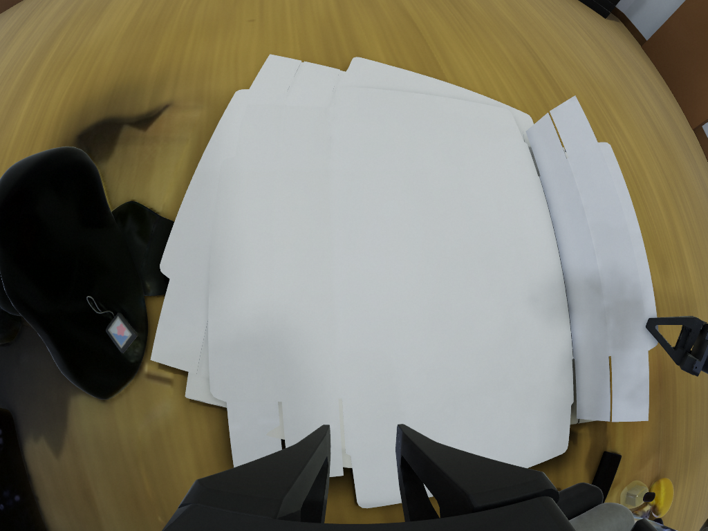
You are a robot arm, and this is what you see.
How far in front of the end effector tip, along its axis, is the white cardboard at 441,278?
a: 10 cm
b: 52 cm
c: 18 cm
d: 30 cm
d
In the wrist-mounted camera's picture, how far above or below the tool's aim does the white cardboard at 441,278 appear?
a: 3 cm up
b: 3 cm down
a
vertical offset of the point at 104,442 from the tool axis in the tool frame?
a: 19 cm up
b: 19 cm down
b
